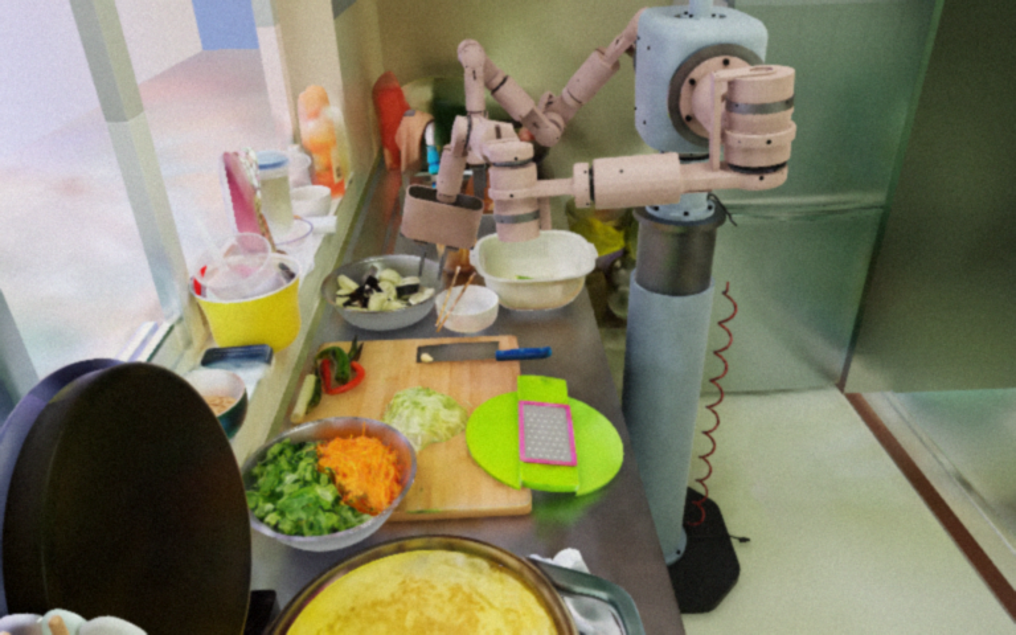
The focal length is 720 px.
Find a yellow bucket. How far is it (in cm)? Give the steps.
Position in the image: (233, 279)
Edges: (193, 270), (301, 268)
Size in the image = sqrt((301 - 193)^2 + (270 - 268)^2) = 108 px
Physical size: about 16.6 cm
Depth = focal length * physical size / size in the image = 720 * 16.6 / 108 = 110.7 cm
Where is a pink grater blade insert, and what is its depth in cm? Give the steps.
Position in the image: (556, 433)
Edges: (518, 434), (573, 433)
Size in the image = sqrt((573 - 518)^2 + (434 - 433)^2) = 55 px
Physical size: about 9.0 cm
Depth = focal length * physical size / size in the image = 720 * 9.0 / 55 = 117.8 cm
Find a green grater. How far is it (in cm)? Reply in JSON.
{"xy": [499, 430], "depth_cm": 115.0}
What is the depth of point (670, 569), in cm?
182.3
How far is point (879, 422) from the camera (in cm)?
234.6
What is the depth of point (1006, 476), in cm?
212.9
